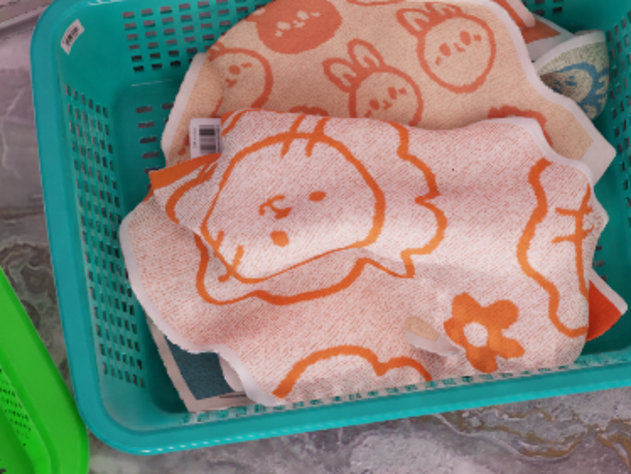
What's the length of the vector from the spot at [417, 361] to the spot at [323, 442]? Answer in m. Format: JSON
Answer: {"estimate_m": 0.09}
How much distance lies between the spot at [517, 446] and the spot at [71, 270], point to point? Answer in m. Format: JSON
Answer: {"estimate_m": 0.28}
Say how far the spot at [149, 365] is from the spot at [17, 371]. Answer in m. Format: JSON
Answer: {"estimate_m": 0.12}
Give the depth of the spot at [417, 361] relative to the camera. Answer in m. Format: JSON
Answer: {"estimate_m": 2.20}
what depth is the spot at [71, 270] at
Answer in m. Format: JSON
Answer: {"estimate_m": 2.17}
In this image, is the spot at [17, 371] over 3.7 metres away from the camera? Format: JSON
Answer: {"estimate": false}
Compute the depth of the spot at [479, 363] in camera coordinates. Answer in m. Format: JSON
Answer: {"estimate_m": 2.19}
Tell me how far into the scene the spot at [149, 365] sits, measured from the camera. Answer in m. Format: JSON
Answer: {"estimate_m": 2.26}
